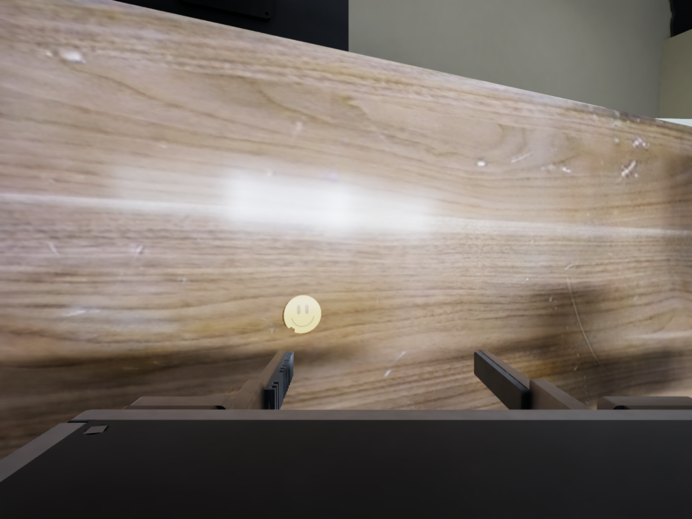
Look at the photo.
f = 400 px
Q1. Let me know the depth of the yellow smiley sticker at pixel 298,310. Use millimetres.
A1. around 264 mm

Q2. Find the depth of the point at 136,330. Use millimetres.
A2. around 230 mm

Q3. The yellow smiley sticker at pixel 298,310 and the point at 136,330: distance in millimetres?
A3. around 96 mm

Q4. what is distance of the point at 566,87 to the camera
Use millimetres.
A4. around 1529 mm

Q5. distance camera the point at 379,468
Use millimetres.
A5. around 68 mm

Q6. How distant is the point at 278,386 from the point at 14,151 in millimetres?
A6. around 185 mm

